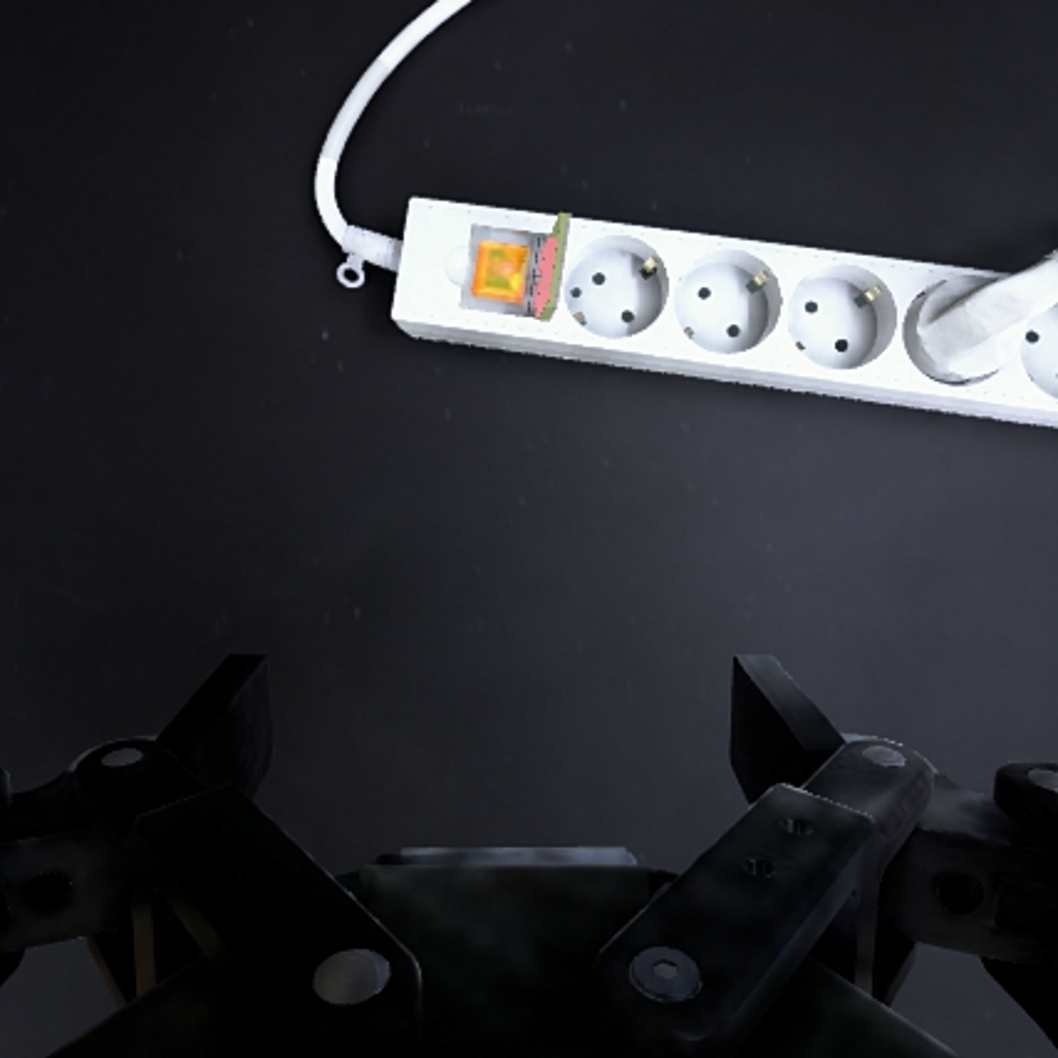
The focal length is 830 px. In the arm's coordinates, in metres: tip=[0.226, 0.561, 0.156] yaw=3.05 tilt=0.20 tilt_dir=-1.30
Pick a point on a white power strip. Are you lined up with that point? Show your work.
White power strip: pixel (457, 286)
Where the gripper would land: (531, 583)
Gap right in the image ≈ -0.028 m
Gap up in the image ≈ 0.117 m
Image right, in the arm's axes = (cos(yaw), sin(yaw)) = (cos(3.05), sin(3.05)) = (-0.996, 0.091)
Image up, in the arm's axes = (-sin(yaw), cos(yaw)) = (-0.091, -0.996)
Move = gap right · image right + gap up · image up = -0.028 · (-0.996, 0.091) + 0.117 · (-0.091, -0.996) = (0.017, -0.119) m
Goal = tip + move = (0.226, 0.561) + (0.017, -0.119) = (0.243, 0.442) m
Distance to move = √(0.017² + (-0.119)²) = 0.120 m
Lined up (within 0.02 m)? 0.120 ≥ 0.02, so no
